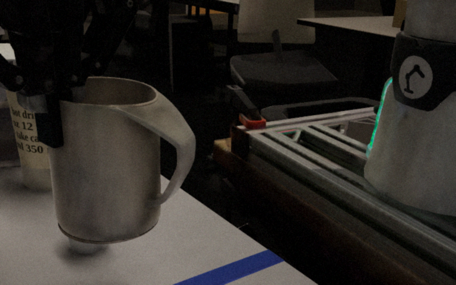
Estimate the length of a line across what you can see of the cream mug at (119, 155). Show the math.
Actual size ~ 12.5 cm
Endpoints: (97, 243), (139, 81)
Size in the image = sqrt((139 - 97)**2 + (243 - 81)**2) = 167 px
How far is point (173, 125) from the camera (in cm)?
34.2
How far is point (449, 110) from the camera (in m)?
0.415
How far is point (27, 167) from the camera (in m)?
0.580
